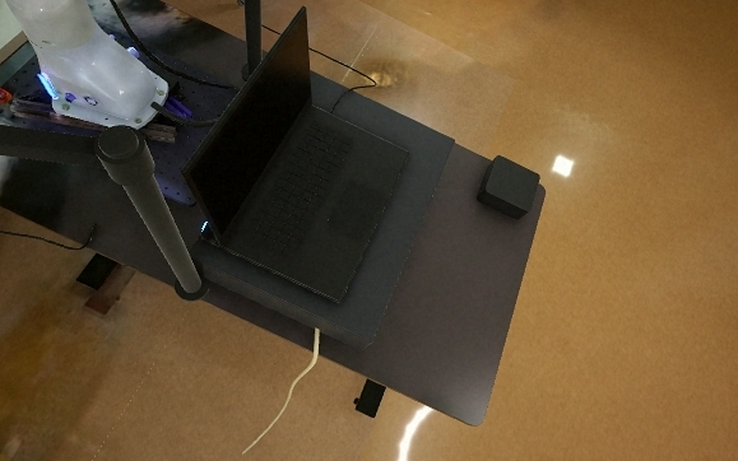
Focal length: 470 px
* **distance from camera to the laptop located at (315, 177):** 35.4 inches
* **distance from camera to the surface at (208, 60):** 43.2 inches
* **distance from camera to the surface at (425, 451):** 65.2 inches
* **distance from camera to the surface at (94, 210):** 36.0 inches
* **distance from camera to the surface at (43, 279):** 64.6 inches
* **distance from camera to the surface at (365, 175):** 36.4 inches
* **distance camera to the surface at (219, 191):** 28.2 inches
